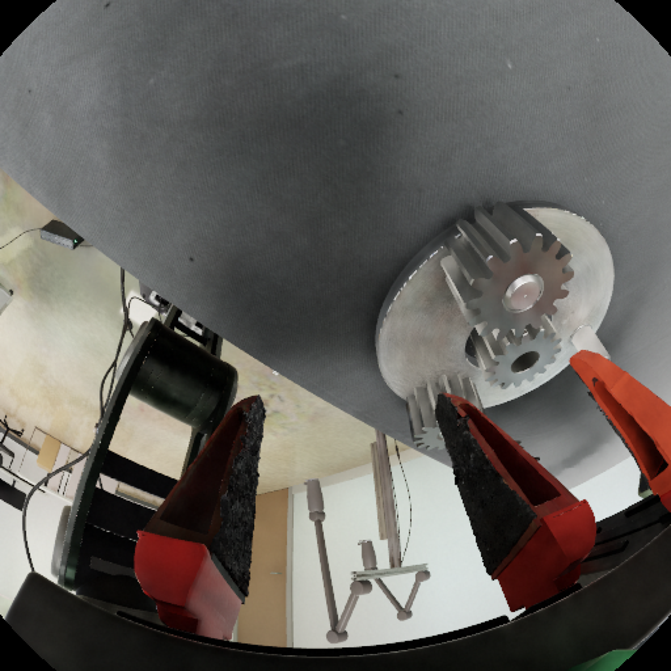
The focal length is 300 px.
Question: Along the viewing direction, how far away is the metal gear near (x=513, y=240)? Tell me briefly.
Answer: Somewhere near 6.9 centimetres.

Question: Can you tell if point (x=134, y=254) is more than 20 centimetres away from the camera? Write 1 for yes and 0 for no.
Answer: 0

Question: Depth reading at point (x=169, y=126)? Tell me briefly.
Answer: 7.0 centimetres.

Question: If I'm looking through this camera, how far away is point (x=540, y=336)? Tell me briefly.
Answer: Roughly 10.7 centimetres from the viewpoint.

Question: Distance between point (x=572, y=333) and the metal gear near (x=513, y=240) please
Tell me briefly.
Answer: Around 10.8 centimetres, point to point.

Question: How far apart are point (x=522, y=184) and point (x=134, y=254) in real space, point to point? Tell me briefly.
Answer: 15.5 centimetres

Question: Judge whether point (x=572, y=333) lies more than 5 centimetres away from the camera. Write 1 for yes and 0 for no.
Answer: 1

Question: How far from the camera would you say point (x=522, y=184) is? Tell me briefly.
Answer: Looks like 8.6 centimetres.

